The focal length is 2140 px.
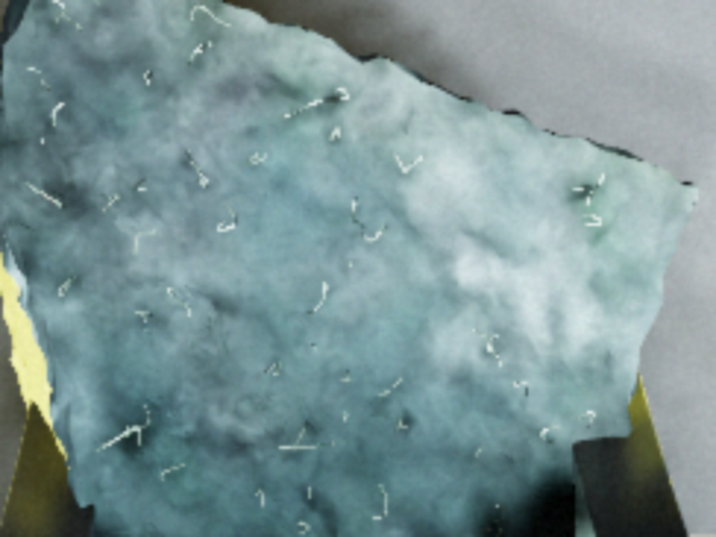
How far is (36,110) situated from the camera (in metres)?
0.172

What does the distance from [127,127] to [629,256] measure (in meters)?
0.044

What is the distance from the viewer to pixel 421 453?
6.83 inches

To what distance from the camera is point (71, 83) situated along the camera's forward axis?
0.173 metres

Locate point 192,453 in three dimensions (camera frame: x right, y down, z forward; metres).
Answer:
(-0.013, 0.015, 0.169)

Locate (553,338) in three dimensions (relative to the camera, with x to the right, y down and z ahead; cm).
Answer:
(1.6, 0.6, 17.8)

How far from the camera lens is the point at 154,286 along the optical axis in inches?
6.74

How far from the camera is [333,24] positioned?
0.782 ft

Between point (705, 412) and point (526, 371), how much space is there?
2.22 inches

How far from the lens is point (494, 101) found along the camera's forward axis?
0.777 ft

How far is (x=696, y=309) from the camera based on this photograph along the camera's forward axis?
231 mm

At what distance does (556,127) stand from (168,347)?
0.258 ft

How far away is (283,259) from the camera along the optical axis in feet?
0.572

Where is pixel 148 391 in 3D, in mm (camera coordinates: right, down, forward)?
(-17, 10, 170)

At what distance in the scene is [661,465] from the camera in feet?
0.571
